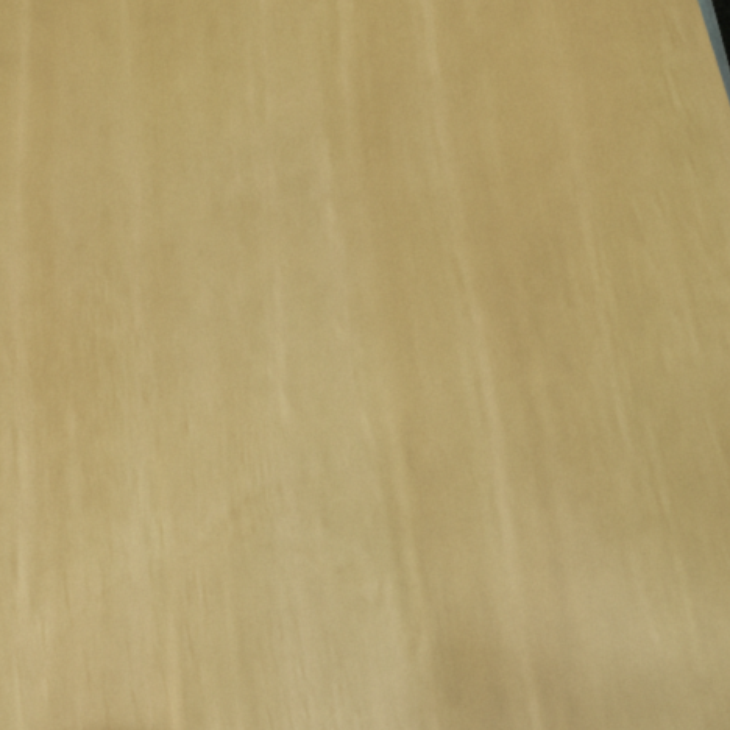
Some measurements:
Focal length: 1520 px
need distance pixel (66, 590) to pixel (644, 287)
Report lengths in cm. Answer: 17.3 cm
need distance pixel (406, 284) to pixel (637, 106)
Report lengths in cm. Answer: 8.5 cm
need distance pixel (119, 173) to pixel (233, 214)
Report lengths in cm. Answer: 3.9 cm
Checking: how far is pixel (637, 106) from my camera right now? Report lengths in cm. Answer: 44.5 cm
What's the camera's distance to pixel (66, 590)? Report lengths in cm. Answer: 38.8 cm
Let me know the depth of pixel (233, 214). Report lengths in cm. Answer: 44.1 cm
